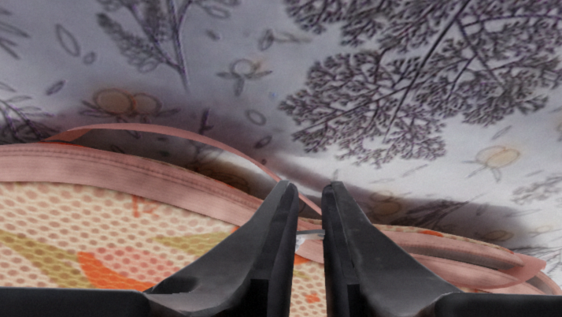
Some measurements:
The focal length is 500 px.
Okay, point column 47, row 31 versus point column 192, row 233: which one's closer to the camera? point column 47, row 31
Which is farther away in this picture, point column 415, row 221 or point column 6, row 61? point column 415, row 221
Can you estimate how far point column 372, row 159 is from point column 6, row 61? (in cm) 10.5
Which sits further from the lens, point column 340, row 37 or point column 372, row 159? point column 372, row 159
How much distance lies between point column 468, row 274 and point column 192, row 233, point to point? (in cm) 9.8
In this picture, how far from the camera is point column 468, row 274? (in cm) 17.4
